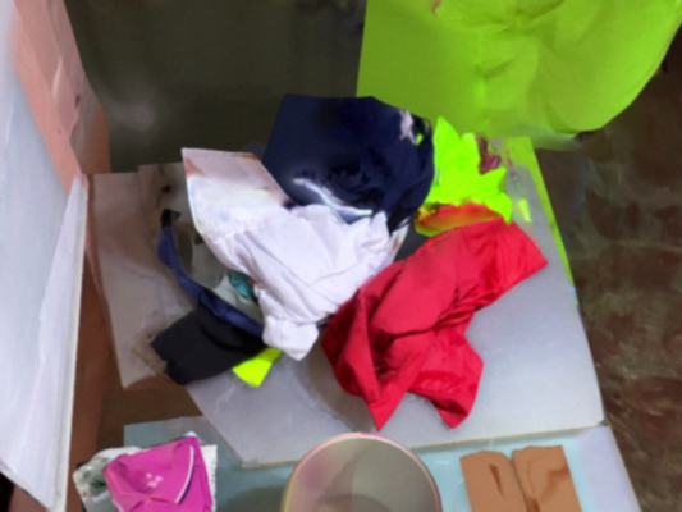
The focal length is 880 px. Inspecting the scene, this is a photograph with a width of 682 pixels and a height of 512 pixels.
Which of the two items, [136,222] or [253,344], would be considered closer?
[253,344]

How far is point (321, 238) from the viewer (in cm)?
192.1

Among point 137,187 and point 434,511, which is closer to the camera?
point 434,511

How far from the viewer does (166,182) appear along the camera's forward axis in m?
2.287

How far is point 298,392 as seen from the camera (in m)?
2.008

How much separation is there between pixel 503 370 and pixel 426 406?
208 mm

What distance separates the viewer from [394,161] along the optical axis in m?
2.048

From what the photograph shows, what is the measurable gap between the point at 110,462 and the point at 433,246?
2.729 ft

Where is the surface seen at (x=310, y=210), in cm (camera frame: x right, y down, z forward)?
(-6.7, -9.9, 192.0)

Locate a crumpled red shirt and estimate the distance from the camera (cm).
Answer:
(376, 325), 188.8 cm

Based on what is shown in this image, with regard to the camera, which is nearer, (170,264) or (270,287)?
(270,287)

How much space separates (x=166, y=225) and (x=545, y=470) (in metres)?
1.070

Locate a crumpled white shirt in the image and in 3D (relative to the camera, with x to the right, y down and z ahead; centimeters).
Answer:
(265,224), at (-16.3, -6.8, 190.4)

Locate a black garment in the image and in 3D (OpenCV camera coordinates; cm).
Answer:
(200, 338), at (-32.0, 18.8, 200.8)

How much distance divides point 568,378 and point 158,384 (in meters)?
0.951

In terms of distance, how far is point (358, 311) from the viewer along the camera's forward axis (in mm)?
1886

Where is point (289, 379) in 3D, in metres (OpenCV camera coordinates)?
(-0.117, 0.284, 2.020)

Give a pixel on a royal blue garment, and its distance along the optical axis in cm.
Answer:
(198, 297), 205.7 cm

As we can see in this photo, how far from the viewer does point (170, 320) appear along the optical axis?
2072 millimetres

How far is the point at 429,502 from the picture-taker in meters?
1.696

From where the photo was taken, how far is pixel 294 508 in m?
1.754
